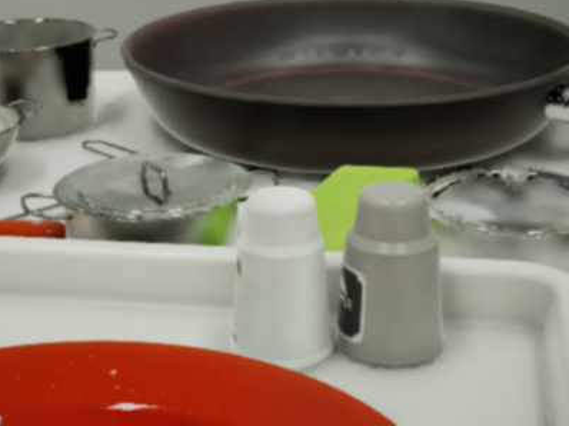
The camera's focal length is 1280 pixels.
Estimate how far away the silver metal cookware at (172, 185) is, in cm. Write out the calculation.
Actual size ≈ 9.8 cm
Edges: (58, 185), (250, 185)
Size in pixels = 250 - 58 = 192 px
Depth = focal length · actual size / size in pixels = 1280 · 9.8 / 192 = 65.3 cm
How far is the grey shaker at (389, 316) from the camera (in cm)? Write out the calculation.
Actual size ≈ 5.6 cm
Edges: (389, 367), (391, 234)
Size in pixels = √((391 - 389)² + (367 - 234)²) = 133 px
Depth = focal length · actual size / size in pixels = 1280 · 5.6 / 133 = 53.9 cm
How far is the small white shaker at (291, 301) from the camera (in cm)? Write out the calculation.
Actual size ≈ 3.9 cm
Edges: (234, 303), (327, 301)
Size in pixels = √((327 - 234)² + (303 - 301)²) = 93 px
Depth = focal length · actual size / size in pixels = 1280 · 3.9 / 93 = 53.7 cm
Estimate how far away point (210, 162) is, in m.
0.679
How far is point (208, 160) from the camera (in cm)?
68.2
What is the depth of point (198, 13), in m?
0.975
